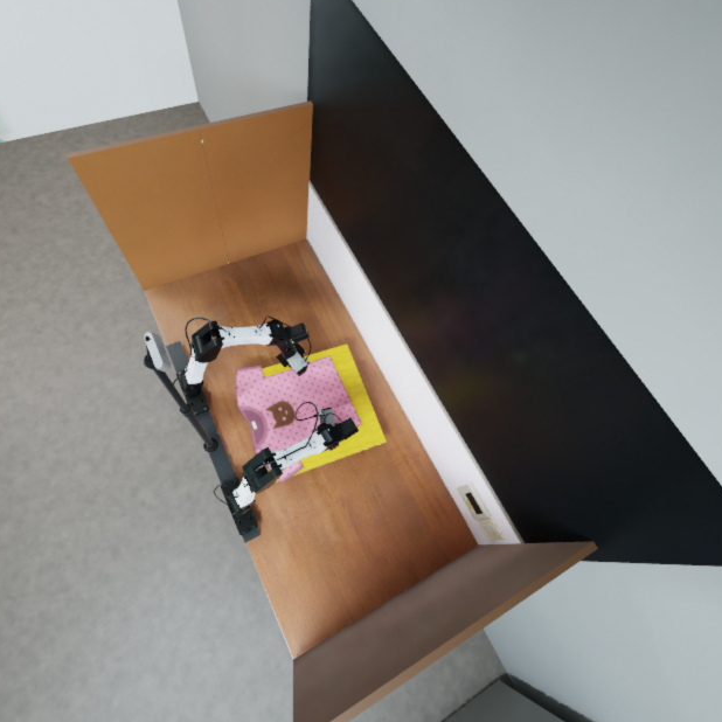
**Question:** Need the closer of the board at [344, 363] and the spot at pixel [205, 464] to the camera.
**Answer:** board at [344, 363]

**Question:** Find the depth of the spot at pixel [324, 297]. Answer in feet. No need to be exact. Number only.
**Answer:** 7

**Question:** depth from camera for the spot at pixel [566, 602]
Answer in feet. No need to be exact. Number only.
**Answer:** 5

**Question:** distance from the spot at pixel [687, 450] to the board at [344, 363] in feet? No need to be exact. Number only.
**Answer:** 4

